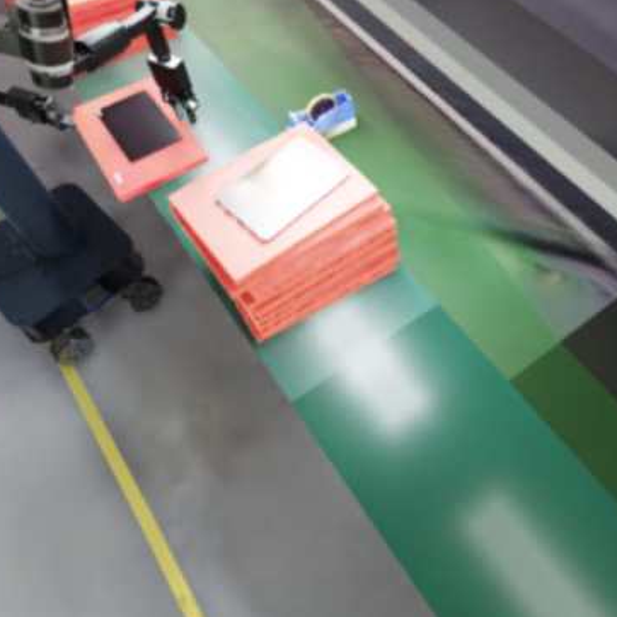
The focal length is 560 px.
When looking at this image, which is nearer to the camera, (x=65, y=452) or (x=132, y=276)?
(x=65, y=452)

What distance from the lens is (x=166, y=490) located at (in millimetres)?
1956

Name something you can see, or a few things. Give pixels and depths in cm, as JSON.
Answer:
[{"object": "orange foam board", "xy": [116, 174], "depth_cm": 160.5}, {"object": "tablet computer", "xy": [130, 113], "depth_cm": 170.3}]

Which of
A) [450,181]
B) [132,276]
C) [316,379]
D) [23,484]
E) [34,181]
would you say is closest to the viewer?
[316,379]

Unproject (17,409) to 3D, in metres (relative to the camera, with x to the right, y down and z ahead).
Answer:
(-1.039, 0.362, 2.139)

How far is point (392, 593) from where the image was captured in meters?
1.744

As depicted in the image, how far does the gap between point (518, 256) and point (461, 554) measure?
2.416 feet

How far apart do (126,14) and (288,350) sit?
1.233 meters

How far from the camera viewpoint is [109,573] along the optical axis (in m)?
1.854

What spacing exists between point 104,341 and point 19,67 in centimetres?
177.9

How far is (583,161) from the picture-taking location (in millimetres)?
590

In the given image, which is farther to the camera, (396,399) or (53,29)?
(396,399)

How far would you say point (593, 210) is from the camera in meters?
1.451

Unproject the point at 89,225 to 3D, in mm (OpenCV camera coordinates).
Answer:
(-816, -317, 2172)

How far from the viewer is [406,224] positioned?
1.478 meters

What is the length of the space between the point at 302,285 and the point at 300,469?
936 mm

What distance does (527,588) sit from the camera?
1059 millimetres

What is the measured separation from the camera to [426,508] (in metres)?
1.143
